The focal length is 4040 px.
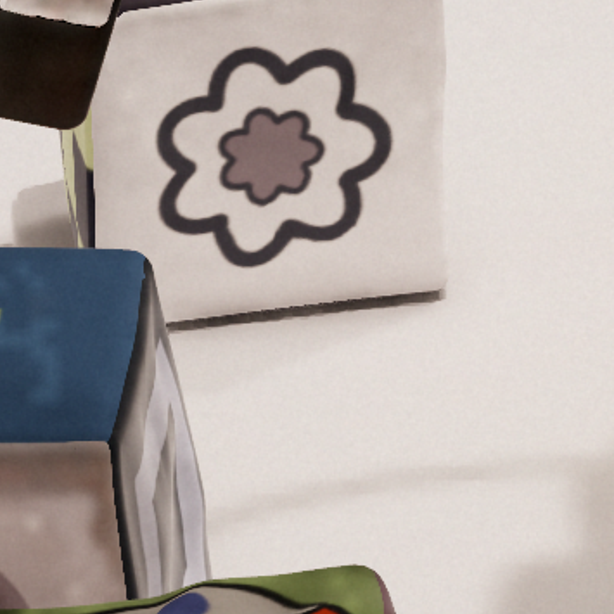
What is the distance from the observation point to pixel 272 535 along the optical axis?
2.570 ft

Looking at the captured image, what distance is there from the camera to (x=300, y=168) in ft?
2.787

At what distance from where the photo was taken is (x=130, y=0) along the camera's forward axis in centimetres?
82.8

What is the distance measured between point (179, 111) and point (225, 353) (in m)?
0.054

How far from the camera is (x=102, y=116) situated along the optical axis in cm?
83.8

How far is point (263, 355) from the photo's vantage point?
853 mm

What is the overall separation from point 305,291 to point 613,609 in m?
0.141

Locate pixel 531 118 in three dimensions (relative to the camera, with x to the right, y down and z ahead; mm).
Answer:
(53, -44, 954)

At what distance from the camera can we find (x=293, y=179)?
850 millimetres

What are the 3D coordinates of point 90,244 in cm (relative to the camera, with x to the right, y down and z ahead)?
(-4.6, -1.3, 85.5)

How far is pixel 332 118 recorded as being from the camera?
845 millimetres

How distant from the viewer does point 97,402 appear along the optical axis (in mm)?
664

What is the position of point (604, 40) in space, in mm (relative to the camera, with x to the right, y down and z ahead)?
(73, -65, 994)

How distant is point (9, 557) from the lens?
2.179 feet

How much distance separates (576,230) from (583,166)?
0.034 meters
